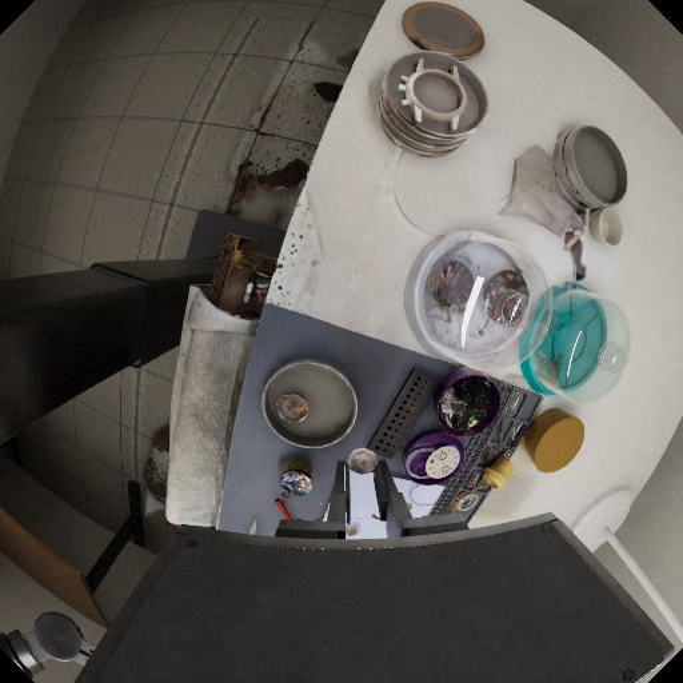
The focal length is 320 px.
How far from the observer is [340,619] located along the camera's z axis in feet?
0.20

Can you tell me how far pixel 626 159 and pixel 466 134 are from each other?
0.683 ft

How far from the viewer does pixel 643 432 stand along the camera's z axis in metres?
0.25

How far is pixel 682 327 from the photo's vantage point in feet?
0.71

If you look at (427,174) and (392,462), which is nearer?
(427,174)

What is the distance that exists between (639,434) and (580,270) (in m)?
0.24

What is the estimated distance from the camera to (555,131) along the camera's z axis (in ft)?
0.59

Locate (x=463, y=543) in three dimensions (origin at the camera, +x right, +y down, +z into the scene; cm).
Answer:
(4.3, 7.1, 9.0)

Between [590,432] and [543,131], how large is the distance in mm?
288

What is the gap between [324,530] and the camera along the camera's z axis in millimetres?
106

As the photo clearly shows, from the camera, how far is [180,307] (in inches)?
22.30

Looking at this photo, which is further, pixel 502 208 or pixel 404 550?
pixel 502 208

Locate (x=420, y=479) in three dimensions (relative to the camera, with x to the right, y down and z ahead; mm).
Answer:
(68, 119, 249)

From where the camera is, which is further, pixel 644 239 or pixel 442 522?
pixel 644 239

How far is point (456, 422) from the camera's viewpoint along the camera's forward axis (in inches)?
8.73

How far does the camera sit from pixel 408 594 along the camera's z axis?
70mm
